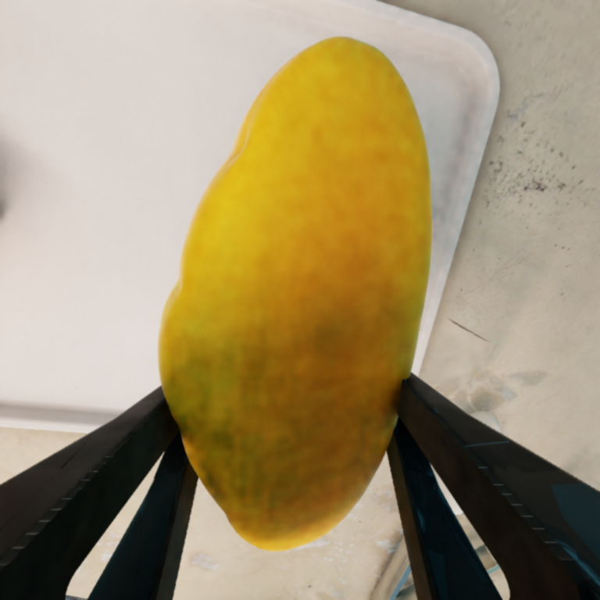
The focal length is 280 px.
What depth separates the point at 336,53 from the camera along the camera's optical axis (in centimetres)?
4.6

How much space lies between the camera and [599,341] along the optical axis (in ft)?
0.707

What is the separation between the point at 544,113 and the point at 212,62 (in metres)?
0.200

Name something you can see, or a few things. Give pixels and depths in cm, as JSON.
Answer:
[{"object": "yellow elongated oval food", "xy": [330, 316], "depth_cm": 5.5}]

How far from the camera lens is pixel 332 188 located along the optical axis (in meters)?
0.049

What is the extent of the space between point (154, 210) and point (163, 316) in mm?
130

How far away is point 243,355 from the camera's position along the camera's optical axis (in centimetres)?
5.2

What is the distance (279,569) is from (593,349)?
31.5cm

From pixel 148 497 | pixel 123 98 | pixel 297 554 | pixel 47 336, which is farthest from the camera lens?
pixel 297 554

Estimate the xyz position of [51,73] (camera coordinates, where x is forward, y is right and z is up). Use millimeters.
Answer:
(139, -125, 114)

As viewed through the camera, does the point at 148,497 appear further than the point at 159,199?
No

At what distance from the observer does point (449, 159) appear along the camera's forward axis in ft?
0.555

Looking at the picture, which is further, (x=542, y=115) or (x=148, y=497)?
(x=542, y=115)

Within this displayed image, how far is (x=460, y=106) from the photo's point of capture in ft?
0.534

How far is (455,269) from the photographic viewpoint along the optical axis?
19.0 centimetres

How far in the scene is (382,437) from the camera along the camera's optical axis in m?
0.072

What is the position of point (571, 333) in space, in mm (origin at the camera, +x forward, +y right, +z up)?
(211, 208, -25)

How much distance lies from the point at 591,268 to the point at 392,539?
0.886 feet
